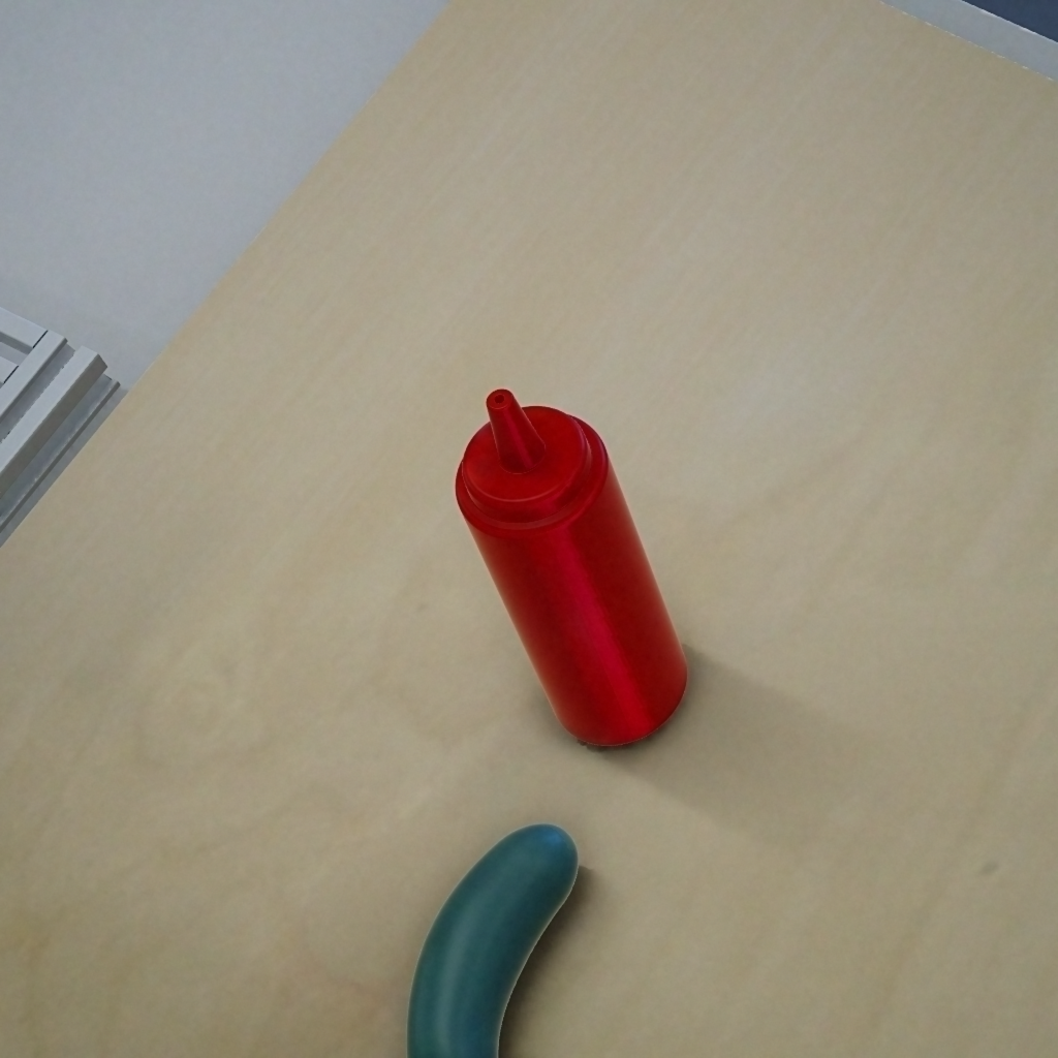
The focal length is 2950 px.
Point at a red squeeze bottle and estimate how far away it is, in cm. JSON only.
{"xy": [559, 591], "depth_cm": 64.5}
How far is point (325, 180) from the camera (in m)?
0.823
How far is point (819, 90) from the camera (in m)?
0.788
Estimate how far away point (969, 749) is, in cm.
66.9
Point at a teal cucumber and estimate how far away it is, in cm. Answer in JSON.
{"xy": [506, 893], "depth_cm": 65.6}
